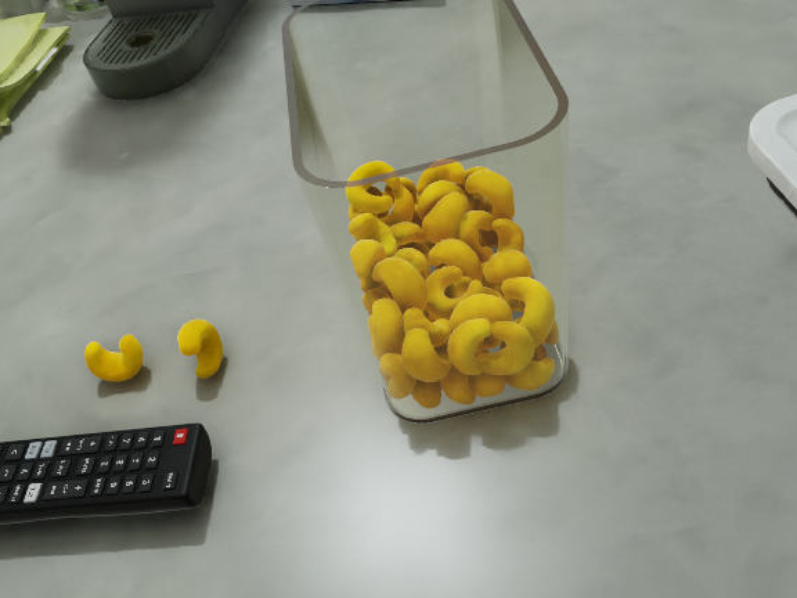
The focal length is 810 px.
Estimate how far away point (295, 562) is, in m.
0.35
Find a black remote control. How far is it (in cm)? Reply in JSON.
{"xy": [76, 465], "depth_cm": 39.1}
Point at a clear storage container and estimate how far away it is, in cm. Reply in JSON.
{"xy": [484, 284], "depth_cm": 32.3}
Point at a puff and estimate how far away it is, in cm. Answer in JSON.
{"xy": [212, 352], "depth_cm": 44.2}
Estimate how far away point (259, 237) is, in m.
0.52
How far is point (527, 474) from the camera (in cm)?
36.0
